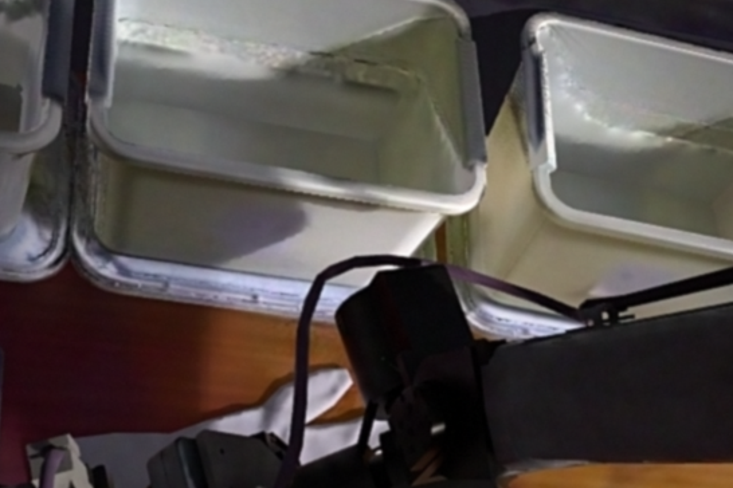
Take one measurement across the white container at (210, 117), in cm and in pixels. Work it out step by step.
Physical size: about 23.4 cm
Edge pixels: (86, 88), (485, 144)
Size in the image = sqrt((485 - 86)^2 + (144 - 88)^2) = 403 px
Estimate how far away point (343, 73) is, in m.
0.817
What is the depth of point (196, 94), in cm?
82.9
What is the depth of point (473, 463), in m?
0.529
